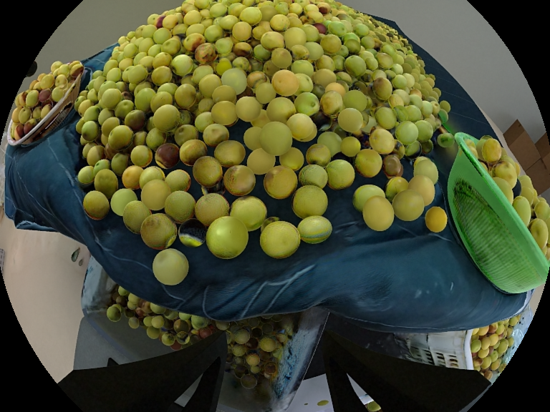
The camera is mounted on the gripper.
I'd like the distance from the camera to the green basket at (476,191). (in centimetres) A rough figure will do. -> 12
How far away does the pale yellow fruit at (169,270) sit from the point where this was shot in centimetres? A rough figure will do. -> 13
If you stretched a string from the pale yellow fruit at (169,270) straight to the green basket at (476,191), how long would it be in centimetres? A rough figure will do. -> 30
How far from the camera would you say the spot at (328,360) is in centimetres? A rough figure will do. -> 7
From this vantage point, how far off is the spot at (114,119) in centimetres? A rough figure will do. -> 18
From the camera, how far is the spot at (91,114) in centimetres? A rough figure will do. -> 18
